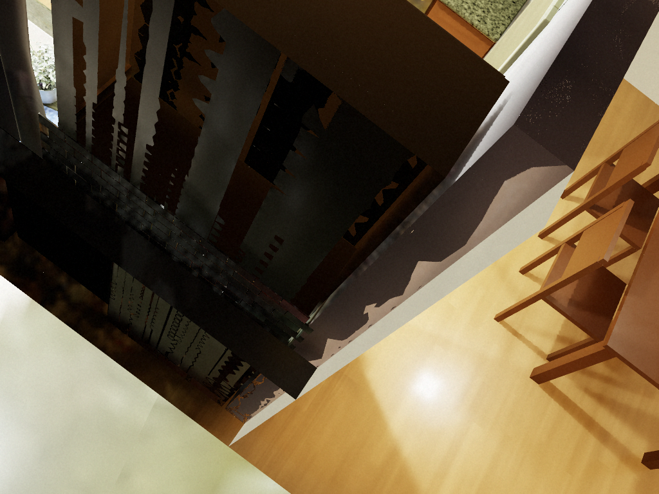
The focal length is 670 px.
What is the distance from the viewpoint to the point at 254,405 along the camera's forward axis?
2924 millimetres

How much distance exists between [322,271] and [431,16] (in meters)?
2.139

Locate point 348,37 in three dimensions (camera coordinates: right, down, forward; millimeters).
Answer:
(36, -399, 1285)

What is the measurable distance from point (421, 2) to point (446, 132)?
2580mm

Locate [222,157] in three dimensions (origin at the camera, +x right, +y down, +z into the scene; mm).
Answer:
(-253, -212, 1590)

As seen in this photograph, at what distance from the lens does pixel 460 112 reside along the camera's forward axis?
1301mm

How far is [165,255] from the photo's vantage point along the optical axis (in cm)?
220.8

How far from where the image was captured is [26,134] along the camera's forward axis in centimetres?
220.2

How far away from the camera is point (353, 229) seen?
208.5cm

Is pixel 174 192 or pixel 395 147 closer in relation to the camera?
pixel 395 147

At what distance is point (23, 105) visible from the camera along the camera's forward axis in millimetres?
2071

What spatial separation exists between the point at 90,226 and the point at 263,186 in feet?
1.883

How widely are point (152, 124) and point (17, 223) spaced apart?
69.04 inches

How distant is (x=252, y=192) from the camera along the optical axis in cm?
211.3

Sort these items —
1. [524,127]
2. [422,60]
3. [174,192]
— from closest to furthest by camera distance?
[524,127] → [422,60] → [174,192]

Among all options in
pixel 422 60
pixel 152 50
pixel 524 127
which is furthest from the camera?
pixel 152 50

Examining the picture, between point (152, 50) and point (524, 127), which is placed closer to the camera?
point (524, 127)

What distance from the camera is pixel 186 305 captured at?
2.165 meters

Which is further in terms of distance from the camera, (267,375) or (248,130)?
(267,375)

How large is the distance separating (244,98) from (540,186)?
611mm

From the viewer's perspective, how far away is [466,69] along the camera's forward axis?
135.3 cm

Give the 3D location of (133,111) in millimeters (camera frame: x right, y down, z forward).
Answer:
(-608, -420, 2091)

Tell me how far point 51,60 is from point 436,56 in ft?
5.384
